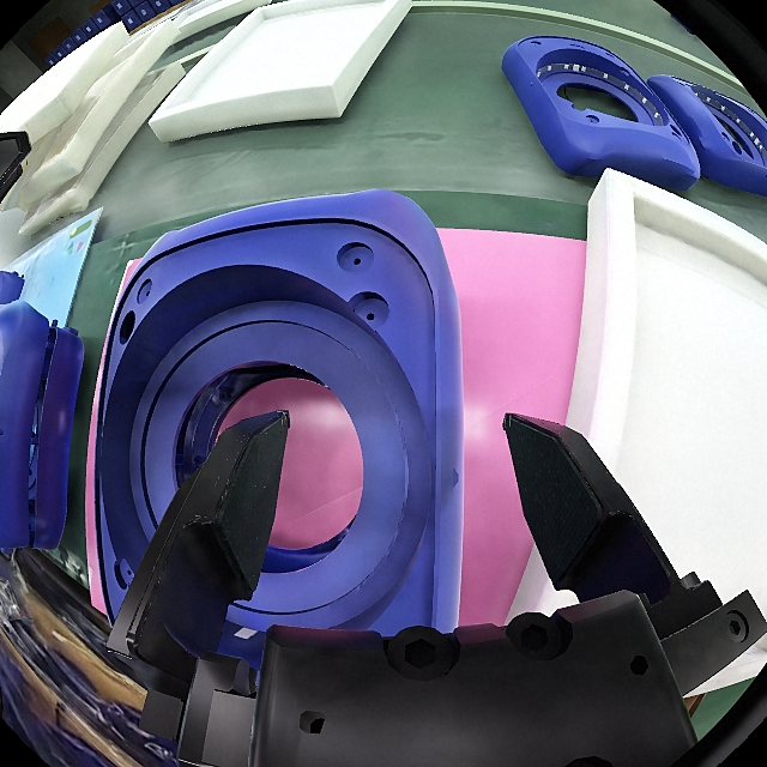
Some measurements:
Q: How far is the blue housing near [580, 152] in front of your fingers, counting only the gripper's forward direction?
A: 0.184 m
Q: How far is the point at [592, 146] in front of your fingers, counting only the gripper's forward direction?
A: 0.178 m
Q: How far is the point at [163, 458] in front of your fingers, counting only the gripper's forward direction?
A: 0.028 m
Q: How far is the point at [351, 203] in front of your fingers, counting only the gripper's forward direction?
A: 0.051 m
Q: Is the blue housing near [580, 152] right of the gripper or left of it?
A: right
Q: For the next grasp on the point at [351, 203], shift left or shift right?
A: left
